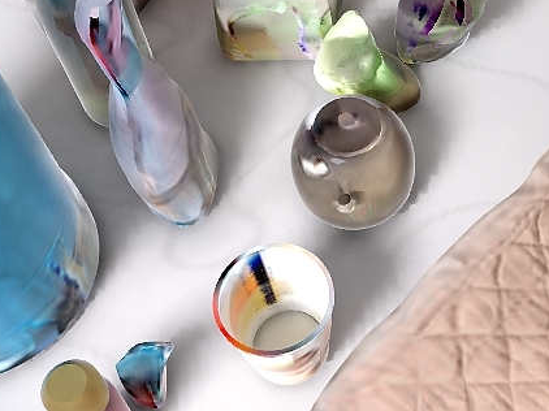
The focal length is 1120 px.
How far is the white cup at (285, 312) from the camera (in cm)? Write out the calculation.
True span: about 8.8 cm
Edges: (233, 260), (327, 354)
Apparent span = sqrt((327 - 233)^2 + (354 - 260)^2) = 133 px
Depth = focal length * true span / apparent span = 1120 * 8.8 / 133 = 74.1 cm
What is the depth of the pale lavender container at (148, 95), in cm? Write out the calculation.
True span: about 4.9 cm
Edges: (109, 117), (175, 82)
Apparent span = sqrt((175 - 109)^2 + (117 - 82)^2) = 75 px
Depth = focal length * true span / apparent span = 1120 * 4.9 / 75 = 73.2 cm
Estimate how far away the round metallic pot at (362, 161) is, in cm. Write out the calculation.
True span: about 8.5 cm
Edges: (290, 161), (414, 161)
Apparent span = 414 - 290 = 124 px
Depth = focal length * true span / apparent span = 1120 * 8.5 / 124 = 76.8 cm
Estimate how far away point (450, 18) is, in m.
0.804
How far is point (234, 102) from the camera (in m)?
0.852
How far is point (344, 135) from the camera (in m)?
0.730
